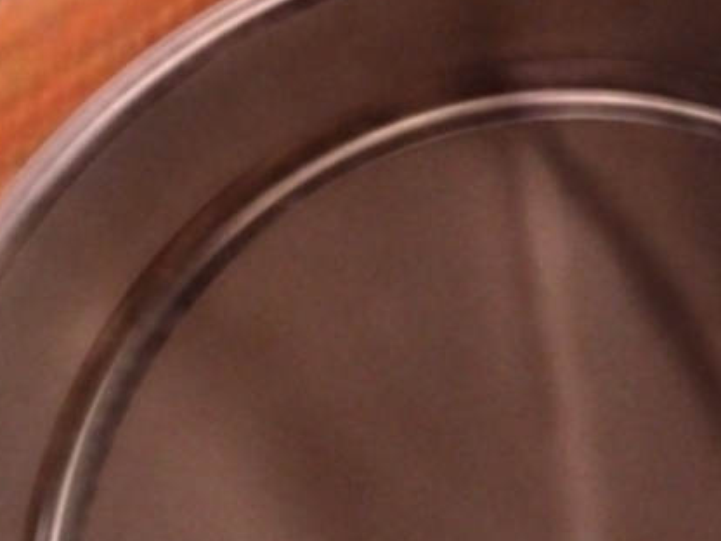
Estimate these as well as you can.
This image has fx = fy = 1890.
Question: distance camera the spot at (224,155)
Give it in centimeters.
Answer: approx. 15.5 cm

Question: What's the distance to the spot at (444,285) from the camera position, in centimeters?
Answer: approx. 16.1 cm

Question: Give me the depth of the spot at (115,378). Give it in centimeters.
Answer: approx. 16.2 cm

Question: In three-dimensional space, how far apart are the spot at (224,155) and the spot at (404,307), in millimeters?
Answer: approx. 20 mm

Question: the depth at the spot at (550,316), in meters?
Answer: approx. 0.159 m

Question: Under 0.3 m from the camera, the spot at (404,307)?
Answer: yep

